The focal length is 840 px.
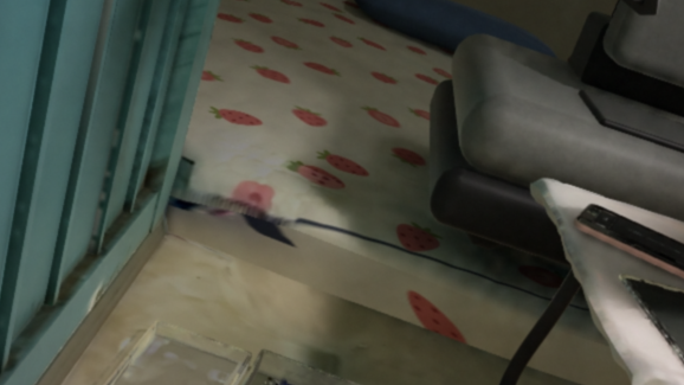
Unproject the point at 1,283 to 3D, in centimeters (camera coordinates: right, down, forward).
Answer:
(-22.3, 6.0, 55.3)

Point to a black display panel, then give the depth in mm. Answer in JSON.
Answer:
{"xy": [682, 321], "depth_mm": 585}

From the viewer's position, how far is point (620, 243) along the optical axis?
697 mm

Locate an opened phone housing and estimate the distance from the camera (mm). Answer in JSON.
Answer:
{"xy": [608, 228], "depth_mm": 730}

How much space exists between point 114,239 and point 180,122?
0.169 m

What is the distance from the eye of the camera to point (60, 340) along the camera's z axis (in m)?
0.692

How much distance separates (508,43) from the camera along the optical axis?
1248mm

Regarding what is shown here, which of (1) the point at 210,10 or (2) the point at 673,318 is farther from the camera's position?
(1) the point at 210,10

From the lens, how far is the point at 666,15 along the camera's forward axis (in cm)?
96.8

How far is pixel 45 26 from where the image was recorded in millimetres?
490

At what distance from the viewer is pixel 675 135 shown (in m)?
0.931

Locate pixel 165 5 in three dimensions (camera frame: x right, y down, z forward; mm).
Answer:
(-159, -168, 764)

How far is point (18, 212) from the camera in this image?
0.534 meters

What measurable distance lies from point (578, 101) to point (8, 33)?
702 mm

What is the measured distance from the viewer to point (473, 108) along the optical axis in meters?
0.891

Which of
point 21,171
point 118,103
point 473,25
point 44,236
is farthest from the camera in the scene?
point 473,25

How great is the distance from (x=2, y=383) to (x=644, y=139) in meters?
0.665

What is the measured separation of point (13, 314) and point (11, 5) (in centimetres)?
22.8

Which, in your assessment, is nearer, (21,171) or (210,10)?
(21,171)
